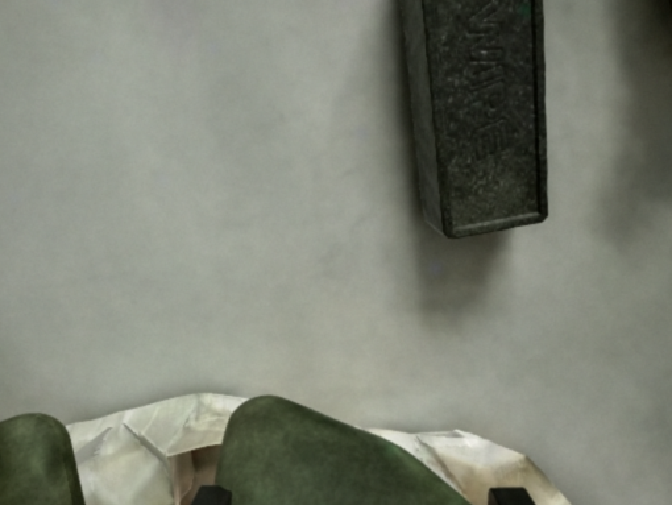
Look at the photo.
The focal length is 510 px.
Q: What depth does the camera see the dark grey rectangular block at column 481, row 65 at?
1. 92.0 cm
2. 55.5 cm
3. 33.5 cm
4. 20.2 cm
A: 4
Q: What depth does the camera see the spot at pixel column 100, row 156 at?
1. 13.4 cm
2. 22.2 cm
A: 2
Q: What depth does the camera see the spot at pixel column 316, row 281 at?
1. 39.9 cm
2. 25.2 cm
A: 2
